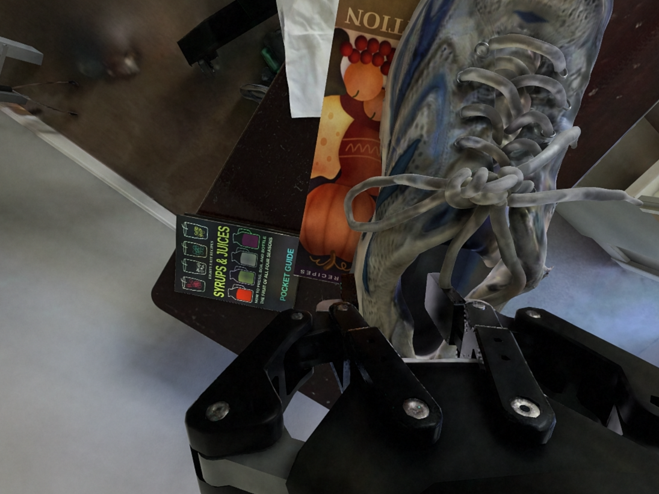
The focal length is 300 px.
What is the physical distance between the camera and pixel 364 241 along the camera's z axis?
212 mm

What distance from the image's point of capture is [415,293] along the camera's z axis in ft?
0.715

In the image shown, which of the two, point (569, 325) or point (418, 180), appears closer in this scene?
point (569, 325)

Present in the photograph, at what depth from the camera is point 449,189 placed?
121 mm

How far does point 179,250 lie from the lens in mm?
525

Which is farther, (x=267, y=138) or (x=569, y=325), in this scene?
(x=267, y=138)

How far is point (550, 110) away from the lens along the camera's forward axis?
0.485ft

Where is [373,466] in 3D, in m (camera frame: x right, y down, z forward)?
(0.009, 0.046, 0.062)

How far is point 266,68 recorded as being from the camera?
3.751 ft

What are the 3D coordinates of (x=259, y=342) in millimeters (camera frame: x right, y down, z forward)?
(-24, 32, 101)

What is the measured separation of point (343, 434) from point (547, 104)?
172 millimetres

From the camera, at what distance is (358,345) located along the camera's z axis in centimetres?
9.2

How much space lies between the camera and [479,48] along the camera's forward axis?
0.150m

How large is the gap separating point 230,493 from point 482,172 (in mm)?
131

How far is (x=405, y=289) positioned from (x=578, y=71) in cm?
15.1

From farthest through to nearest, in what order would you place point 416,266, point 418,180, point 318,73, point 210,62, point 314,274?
point 210,62, point 318,73, point 314,274, point 416,266, point 418,180

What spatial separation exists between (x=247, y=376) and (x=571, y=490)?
74 mm
